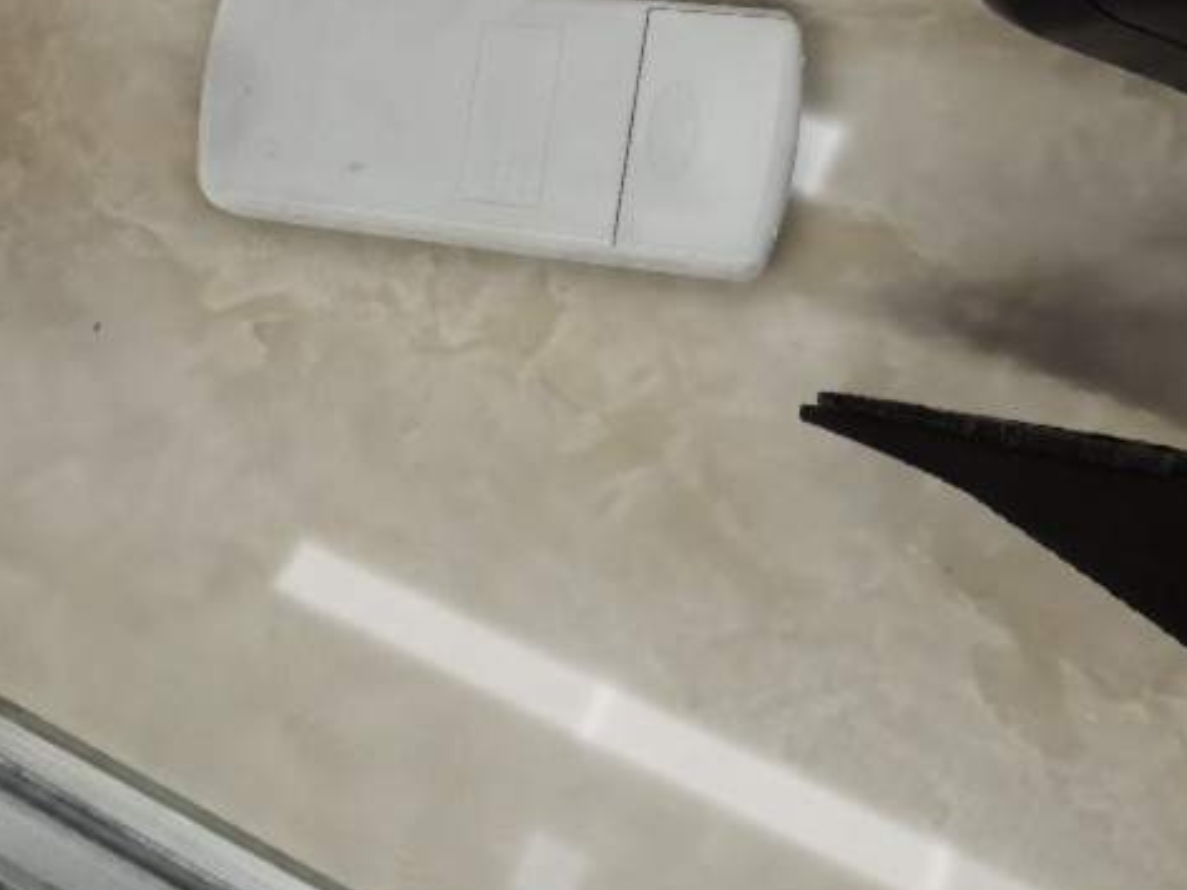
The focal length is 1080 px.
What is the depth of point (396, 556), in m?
0.25
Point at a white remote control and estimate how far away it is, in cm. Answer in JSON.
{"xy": [335, 81], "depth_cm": 23.3}
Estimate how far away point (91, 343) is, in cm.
26.8
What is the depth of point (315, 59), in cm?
23.4
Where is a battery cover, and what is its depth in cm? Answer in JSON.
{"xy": [680, 192], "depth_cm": 21.7}
